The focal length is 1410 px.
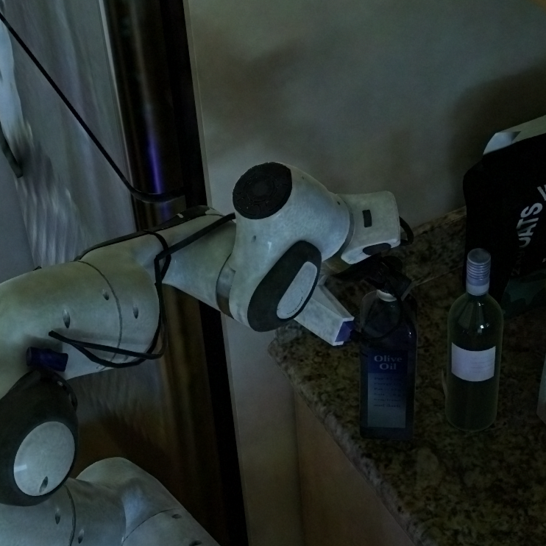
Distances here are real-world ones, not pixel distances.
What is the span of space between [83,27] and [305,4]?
0.292 meters

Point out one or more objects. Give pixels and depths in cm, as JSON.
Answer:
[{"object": "glass bottle", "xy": [482, 346], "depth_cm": 187.5}]

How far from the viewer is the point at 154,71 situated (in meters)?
1.770

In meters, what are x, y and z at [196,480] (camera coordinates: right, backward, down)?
(-0.125, -2.326, 0.342)

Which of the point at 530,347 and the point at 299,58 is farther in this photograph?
the point at 530,347

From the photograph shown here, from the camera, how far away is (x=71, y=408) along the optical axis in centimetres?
125.5

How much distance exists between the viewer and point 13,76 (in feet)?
7.682

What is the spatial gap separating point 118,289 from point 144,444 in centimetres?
122.2

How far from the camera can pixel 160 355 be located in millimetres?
1364

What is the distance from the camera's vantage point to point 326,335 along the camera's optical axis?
1619 mm

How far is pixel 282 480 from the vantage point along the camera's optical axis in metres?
2.386

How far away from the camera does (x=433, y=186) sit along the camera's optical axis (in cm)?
212.7

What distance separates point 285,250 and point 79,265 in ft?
0.860

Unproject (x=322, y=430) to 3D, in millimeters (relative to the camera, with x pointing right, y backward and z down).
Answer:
(77, -2188, 243)

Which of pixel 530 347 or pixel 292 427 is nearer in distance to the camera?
pixel 530 347

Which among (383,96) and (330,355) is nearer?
(383,96)

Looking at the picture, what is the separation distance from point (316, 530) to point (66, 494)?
1120mm

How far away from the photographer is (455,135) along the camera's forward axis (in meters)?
2.082
